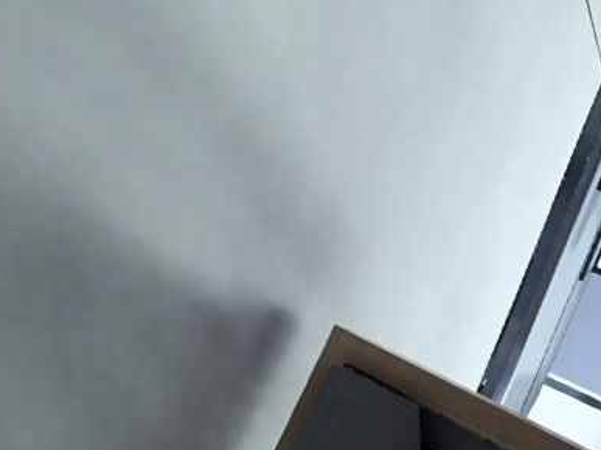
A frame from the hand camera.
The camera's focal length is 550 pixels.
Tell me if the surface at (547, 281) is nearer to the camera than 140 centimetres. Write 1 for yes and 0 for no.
1
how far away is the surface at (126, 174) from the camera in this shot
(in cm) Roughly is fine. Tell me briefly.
Close to 12 centimetres.
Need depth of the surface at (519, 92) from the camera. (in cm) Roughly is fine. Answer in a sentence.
I'd estimate 33 centimetres.
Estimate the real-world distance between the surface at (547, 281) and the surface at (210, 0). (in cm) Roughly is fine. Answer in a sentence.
They're about 115 centimetres apart.
